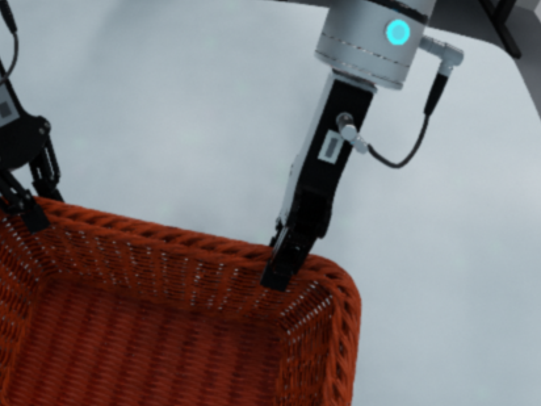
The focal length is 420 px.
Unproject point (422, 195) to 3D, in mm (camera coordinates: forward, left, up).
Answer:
(456, -171, 8)

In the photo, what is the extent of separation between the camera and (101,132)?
457mm

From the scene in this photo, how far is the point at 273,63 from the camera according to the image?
0.545 meters

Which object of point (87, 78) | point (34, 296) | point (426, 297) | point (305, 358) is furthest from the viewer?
point (87, 78)

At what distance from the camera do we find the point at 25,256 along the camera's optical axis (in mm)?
329

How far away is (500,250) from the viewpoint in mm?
428

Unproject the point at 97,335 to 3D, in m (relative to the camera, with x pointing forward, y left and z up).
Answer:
(0.330, 0.147, -0.115)

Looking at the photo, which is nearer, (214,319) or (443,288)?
(214,319)

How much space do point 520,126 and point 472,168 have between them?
0.482 ft

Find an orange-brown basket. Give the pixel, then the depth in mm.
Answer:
(172,386), 315 mm

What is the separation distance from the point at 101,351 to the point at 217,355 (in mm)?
99

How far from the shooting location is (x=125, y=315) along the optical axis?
13.46 inches

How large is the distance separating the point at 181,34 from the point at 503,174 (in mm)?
479

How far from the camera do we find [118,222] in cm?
29.9

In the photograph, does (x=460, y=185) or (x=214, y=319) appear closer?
(x=214, y=319)

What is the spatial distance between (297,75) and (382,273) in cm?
28.3

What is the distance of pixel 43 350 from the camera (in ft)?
1.032

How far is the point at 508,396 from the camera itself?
1.121ft
